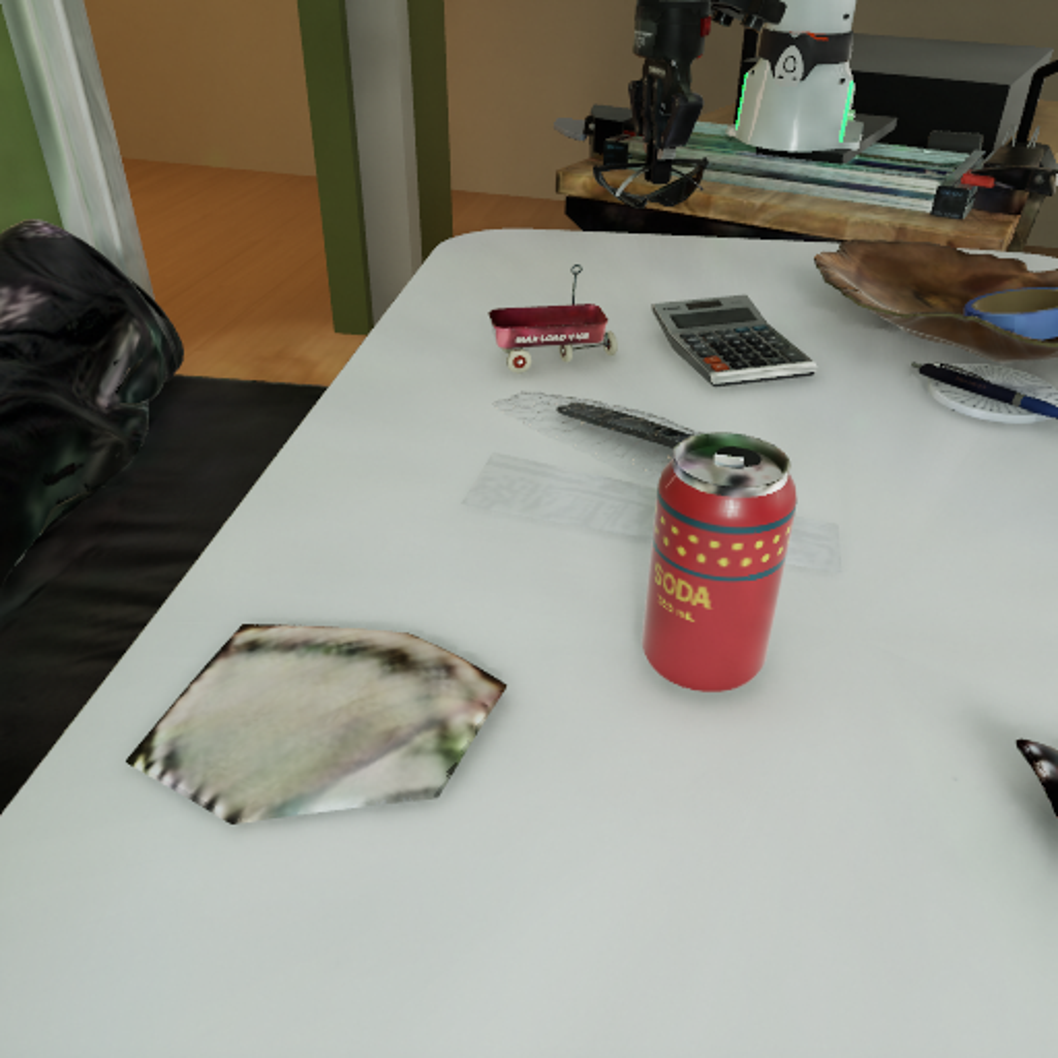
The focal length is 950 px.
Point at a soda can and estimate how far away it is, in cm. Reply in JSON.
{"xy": [738, 552], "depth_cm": 43.3}
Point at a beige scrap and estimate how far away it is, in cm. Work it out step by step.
Pixel: (383, 734)
Edges: (155, 724), (483, 724)
Apparent size = 483 − 155 = 328 px
Actual size ≈ 15.9 cm
Depth = focal length × actual size / apparent size = 950 × 15.9 / 328 = 46.1 cm
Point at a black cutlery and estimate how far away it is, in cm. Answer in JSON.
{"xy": [639, 455], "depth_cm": 67.0}
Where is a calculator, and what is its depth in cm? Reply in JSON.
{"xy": [718, 352], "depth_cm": 82.8}
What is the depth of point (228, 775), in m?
0.431
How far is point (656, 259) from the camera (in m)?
1.098
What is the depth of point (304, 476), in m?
0.673
